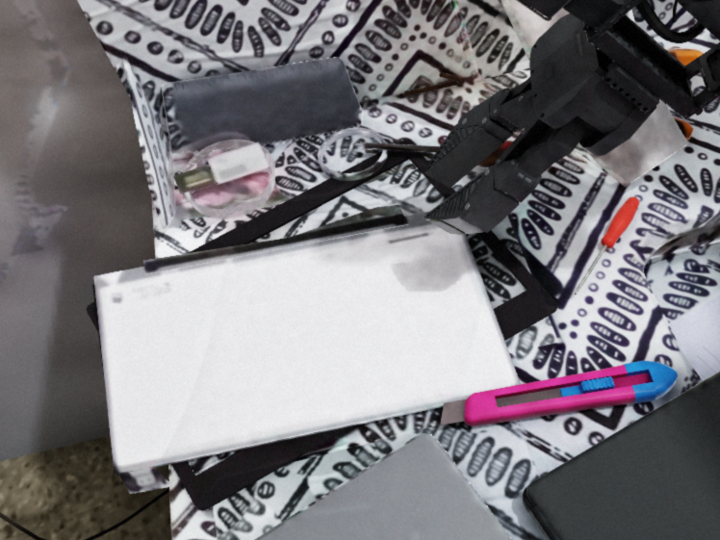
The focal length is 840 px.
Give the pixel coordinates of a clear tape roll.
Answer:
(351, 176)

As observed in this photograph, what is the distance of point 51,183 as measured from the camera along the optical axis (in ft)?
3.09

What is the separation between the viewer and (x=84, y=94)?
0.85 m

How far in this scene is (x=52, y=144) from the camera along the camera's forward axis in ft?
2.94

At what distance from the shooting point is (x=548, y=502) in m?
0.56

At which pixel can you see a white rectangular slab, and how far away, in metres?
(298, 351), 0.662 metres

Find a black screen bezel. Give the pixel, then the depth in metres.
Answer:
(215, 482), 0.609 metres

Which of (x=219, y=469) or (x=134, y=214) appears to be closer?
(x=219, y=469)

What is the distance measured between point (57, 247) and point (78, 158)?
15.7 cm

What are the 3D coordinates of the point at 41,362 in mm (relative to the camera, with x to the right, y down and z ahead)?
(-462, 134, 1213)

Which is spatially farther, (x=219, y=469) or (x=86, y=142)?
(x=86, y=142)

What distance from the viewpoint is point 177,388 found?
2.148 feet

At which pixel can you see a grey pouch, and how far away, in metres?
[253,98], 0.771 metres

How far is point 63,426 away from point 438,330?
0.92m

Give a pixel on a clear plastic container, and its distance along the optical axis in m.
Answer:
(236,209), 0.745 m

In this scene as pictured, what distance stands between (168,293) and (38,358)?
0.59m

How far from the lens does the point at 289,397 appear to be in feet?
2.10

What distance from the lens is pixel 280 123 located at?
791 mm

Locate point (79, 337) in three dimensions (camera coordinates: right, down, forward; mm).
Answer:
(-397, 95, 1182)

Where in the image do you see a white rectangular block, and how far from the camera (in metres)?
(245, 163), 0.772 metres

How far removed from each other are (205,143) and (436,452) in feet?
1.24

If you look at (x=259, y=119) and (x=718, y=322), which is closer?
(x=718, y=322)

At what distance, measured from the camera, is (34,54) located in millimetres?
805
